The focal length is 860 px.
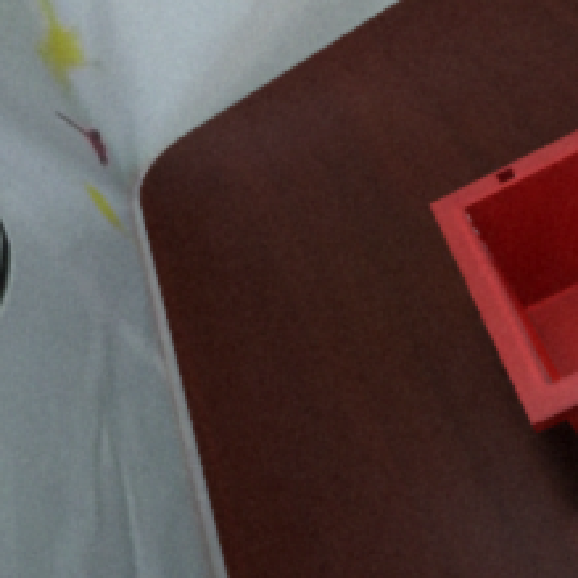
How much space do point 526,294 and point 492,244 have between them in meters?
0.034

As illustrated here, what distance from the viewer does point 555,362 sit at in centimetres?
34.3

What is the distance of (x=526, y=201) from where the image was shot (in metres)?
0.329

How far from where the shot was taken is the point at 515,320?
0.933 ft

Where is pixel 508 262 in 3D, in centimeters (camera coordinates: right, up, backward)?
(9.4, 1.1, -34.8)

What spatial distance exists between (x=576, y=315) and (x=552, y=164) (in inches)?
2.69

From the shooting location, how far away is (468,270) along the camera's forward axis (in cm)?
30.7

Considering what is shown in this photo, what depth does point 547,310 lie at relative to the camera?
0.360m

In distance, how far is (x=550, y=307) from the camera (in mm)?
360

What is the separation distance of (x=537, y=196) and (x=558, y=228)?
0.065 feet

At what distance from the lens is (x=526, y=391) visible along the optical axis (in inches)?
10.48

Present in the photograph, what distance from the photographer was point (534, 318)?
0.360m

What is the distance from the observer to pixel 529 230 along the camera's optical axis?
0.339 m

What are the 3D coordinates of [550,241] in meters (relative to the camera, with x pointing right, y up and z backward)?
(0.110, 0.019, -0.344)

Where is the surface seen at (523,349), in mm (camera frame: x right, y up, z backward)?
(79, -20, -276)
